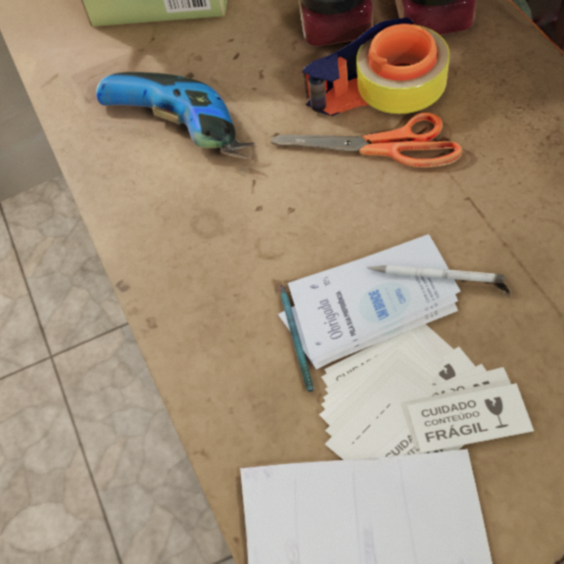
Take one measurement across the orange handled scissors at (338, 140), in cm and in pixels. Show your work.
Physical size ~ 18.1 cm
Edge pixels: (271, 140), (431, 140)
Apparent size = 431 - 271 = 160 px
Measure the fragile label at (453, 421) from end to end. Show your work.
Physical size ~ 10.2 cm
Edge pixels: (414, 429), (524, 407)
Apparent size = sqrt((524 - 414)**2 + (429 - 407)**2) = 112 px
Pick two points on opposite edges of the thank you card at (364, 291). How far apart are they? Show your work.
Physical size ~ 16.2 cm
Edge pixels: (299, 321), (442, 257)
Apparent size = sqrt((442 - 299)**2 + (321 - 257)**2) = 157 px
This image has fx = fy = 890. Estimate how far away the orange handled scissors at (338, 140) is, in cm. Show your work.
Distance = focal length * physical size / apparent size = 890 * 18.1 / 160 = 100.7 cm
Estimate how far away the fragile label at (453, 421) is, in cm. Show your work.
Distance = focal length * physical size / apparent size = 890 * 10.2 / 112 = 81.1 cm
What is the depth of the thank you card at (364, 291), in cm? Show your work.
Distance = focal length * physical size / apparent size = 890 * 16.2 / 157 = 91.8 cm
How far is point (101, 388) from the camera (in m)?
2.01
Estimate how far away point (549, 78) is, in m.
1.02
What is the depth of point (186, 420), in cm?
88.8
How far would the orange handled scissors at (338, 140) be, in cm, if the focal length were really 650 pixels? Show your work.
Distance = focal length * physical size / apparent size = 650 * 18.1 / 160 = 73.5 cm
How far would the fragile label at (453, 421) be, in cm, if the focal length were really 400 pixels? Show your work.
Distance = focal length * physical size / apparent size = 400 * 10.2 / 112 = 36.4 cm
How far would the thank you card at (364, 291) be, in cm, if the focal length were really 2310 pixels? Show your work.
Distance = focal length * physical size / apparent size = 2310 * 16.2 / 157 = 238.4 cm
